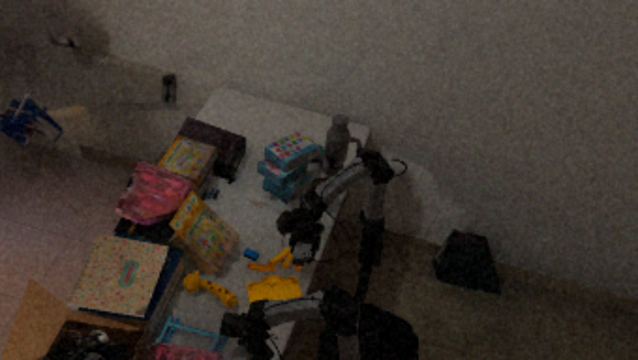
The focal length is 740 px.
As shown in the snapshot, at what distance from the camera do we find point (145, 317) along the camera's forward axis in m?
2.27

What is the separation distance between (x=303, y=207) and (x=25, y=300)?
0.86 metres

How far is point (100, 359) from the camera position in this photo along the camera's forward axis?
6.930 feet

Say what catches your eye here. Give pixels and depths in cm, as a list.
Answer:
- pink plastic package (152, 190): 260.5 cm
- sketch book (111, 289): 232.2 cm
- brown cardboard box (32, 332): 211.5 cm

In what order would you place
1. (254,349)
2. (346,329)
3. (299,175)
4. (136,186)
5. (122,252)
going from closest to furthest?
(346,329), (254,349), (122,252), (136,186), (299,175)

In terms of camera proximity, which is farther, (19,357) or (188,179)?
(188,179)

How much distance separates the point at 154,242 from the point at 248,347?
556 mm

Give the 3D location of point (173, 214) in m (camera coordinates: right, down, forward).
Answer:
(-0.495, 0.118, 2.566)

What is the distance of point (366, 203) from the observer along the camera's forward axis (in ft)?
8.33

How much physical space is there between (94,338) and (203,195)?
74.9cm

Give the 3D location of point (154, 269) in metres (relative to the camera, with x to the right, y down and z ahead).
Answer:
(-0.520, 0.283, 2.391)

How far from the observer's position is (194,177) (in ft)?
8.85

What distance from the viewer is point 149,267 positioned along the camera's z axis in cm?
239.5

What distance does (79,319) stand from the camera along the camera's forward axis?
87.60 inches

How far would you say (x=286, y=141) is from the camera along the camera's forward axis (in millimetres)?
2740

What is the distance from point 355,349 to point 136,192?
1.00 meters

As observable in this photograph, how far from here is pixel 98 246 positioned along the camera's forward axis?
95.99 inches

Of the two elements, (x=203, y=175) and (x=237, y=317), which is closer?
(x=237, y=317)
